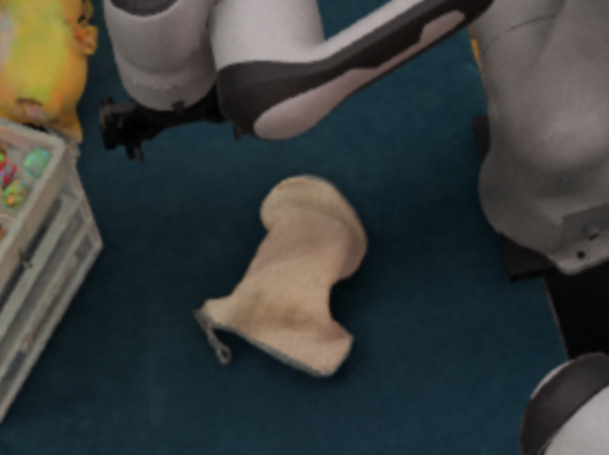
Along the viewing direction, how far away is the spot at pixel (402, 59) in metres? 3.89m
Is the spot at pixel (96, 59) at less than 10m from the camera? Write 1 for yes and 0 for no. 1
By how much does the camera's distance to the spot at pixel (421, 187) exceed its distance to the spot at pixel (256, 68) in metres? 0.62m
Please report the distance between the lens and the yellow plush toy at (24, 76). Give it in metres. 4.48m
How far away from the viewer does the spot at pixel (393, 440) sit in metres? 4.40m
What is the depth value of the spot at pixel (332, 393) in metres? 4.42m
How far into the scene is the spot at pixel (57, 85), counting from the camera in metres? 4.48m
